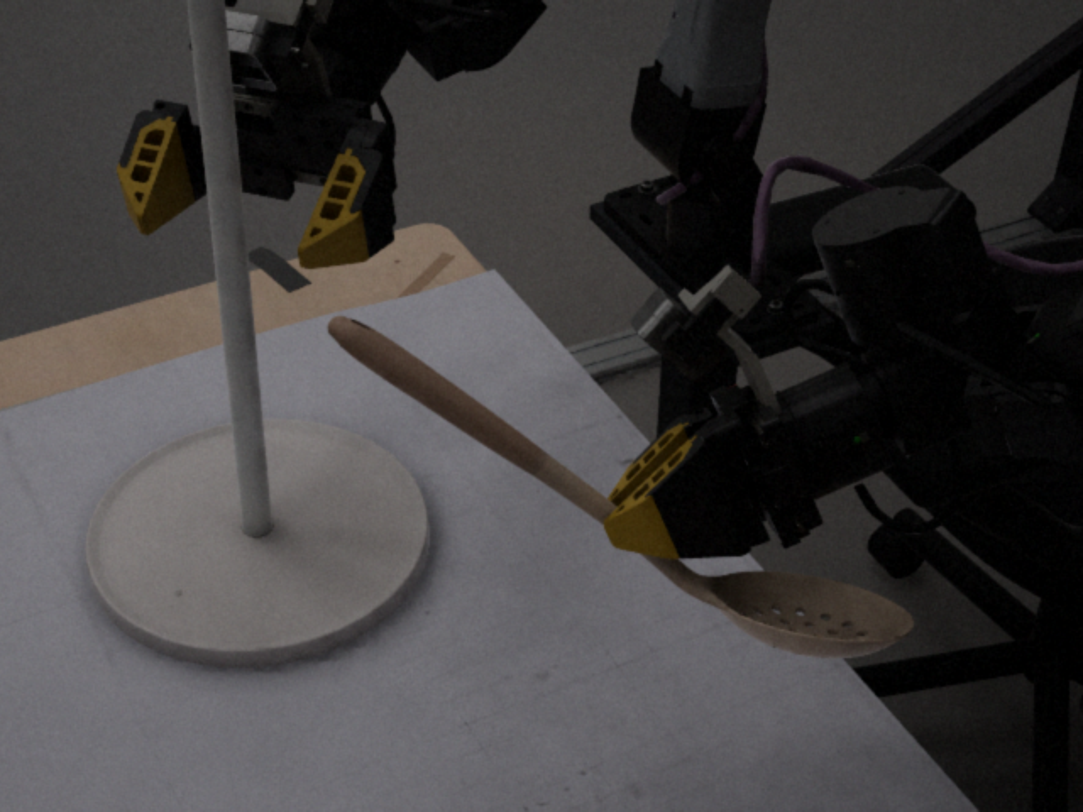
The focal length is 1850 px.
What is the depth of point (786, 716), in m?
1.038
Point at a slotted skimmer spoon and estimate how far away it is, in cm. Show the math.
Location: (867, 611)
Endpoints: (684, 590), (906, 635)
Size in pixels = sqrt((906 - 684)^2 + (635 - 590)^2) = 227 px
Real size: about 11.5 cm
Depth = focal length * real size / size in pixels = 1850 * 11.5 / 227 = 93.7 cm
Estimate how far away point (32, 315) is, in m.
2.461
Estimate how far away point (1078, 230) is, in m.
2.662
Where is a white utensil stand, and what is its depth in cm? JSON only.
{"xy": [330, 504], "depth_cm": 115.7}
